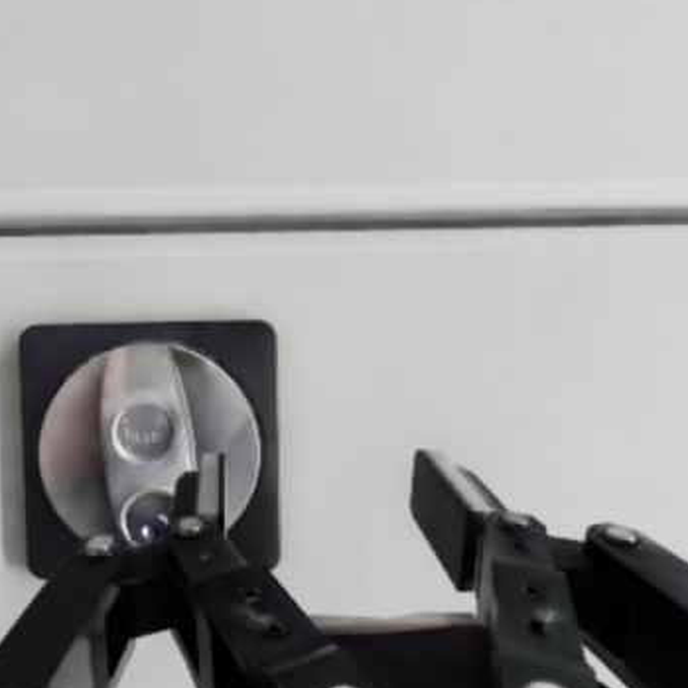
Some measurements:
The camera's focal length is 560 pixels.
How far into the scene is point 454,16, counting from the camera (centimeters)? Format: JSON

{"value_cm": 20.6}

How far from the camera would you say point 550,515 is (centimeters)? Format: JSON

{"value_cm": 21.5}

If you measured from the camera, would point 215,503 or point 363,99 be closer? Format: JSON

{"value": "point 215,503"}

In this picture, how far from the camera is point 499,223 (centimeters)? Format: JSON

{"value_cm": 23.1}

